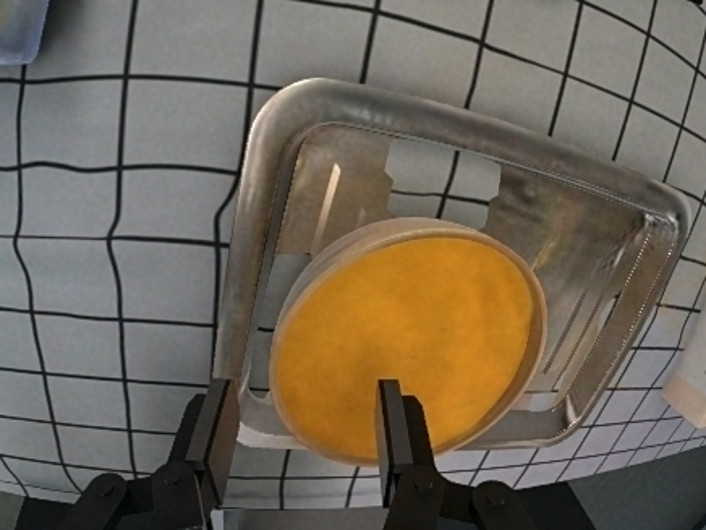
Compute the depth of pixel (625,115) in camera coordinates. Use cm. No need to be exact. 21cm
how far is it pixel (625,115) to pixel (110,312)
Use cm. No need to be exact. 28cm
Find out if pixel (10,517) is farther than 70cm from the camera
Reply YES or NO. YES
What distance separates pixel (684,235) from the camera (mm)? 229mm
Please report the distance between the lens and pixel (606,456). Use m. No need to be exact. 0.35m
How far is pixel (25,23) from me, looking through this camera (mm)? 113mm
